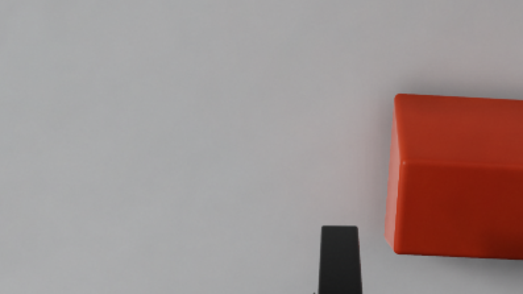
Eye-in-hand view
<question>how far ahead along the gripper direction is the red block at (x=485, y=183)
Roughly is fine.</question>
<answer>Still 3 cm.</answer>
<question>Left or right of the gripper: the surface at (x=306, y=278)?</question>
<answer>left</answer>
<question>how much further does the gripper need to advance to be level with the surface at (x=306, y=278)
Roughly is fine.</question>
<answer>About 6 cm, forward only.</answer>
